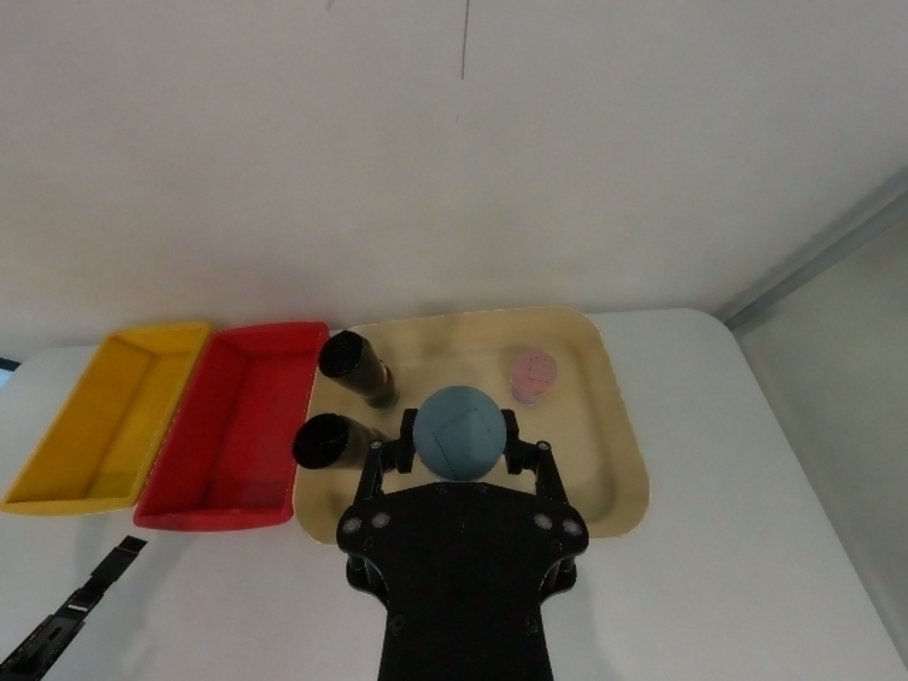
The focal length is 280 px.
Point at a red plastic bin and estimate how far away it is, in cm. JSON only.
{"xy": [213, 477], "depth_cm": 38.2}
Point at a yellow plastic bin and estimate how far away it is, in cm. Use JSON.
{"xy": [108, 427], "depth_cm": 42.2}
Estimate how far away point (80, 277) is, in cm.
36.1
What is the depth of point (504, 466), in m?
0.346
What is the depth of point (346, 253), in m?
0.325
